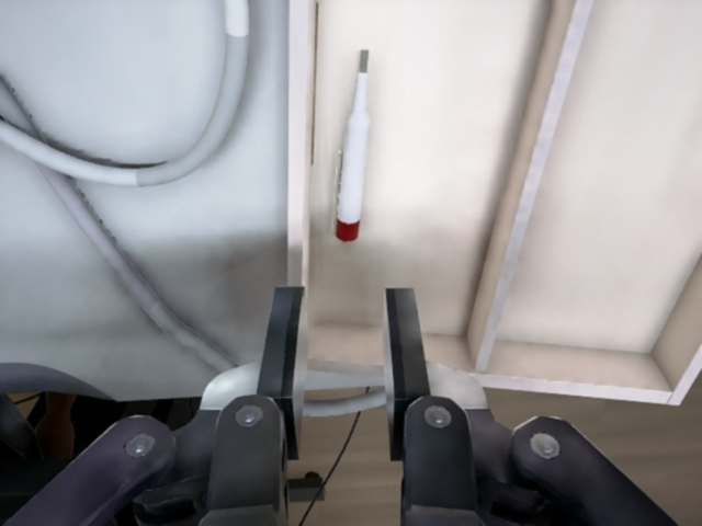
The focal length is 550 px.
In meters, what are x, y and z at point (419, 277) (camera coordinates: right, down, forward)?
(0.032, 0.007, 0.257)

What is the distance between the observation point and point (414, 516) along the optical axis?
0.274 feet

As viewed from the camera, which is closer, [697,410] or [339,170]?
[339,170]

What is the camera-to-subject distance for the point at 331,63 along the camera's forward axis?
0.20 metres

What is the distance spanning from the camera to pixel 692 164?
218mm

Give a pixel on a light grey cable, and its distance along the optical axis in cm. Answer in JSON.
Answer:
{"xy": [151, 304], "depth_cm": 26.6}

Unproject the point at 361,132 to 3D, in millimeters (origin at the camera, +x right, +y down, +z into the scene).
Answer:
(4, -49, 208)

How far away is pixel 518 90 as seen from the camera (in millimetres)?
206

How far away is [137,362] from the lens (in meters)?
0.30

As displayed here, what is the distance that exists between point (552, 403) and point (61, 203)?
1.36 meters

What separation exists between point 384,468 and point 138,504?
5.052ft

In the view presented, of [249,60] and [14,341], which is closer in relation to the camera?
[249,60]

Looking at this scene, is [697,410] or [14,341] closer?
[14,341]

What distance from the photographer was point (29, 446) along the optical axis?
418 millimetres

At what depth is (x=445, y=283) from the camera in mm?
258

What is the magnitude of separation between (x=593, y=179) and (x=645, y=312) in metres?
0.08

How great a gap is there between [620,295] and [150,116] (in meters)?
0.22

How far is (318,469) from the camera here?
1552 mm
